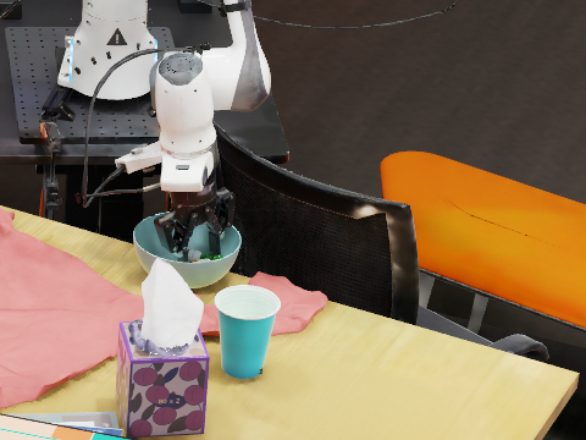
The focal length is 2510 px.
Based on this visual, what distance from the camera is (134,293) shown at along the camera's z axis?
390.4cm

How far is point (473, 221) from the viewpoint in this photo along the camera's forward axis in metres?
5.002

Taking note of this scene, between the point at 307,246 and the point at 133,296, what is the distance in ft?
1.159

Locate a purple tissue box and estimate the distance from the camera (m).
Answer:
(170, 386), 3.517 m

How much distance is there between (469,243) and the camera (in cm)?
492.2

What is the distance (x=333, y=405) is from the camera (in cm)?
366.4

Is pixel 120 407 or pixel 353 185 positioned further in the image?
pixel 353 185

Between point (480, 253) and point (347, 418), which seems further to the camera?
point (480, 253)

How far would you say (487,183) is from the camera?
16.925 feet

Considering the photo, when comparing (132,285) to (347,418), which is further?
(132,285)

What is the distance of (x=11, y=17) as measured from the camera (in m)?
4.671

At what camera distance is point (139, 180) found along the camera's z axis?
14.185 ft

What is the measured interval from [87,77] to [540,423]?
43.39 inches

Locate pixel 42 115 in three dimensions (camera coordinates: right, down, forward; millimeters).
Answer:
(-428, -178, 4284)

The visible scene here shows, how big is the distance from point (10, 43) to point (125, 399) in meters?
1.195

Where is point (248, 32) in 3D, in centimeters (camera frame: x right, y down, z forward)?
(-6.8, -28.8, 385.7)

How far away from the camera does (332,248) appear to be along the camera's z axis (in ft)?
13.182

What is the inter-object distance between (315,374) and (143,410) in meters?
0.323

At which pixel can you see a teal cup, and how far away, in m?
(258, 309), 3.726 m
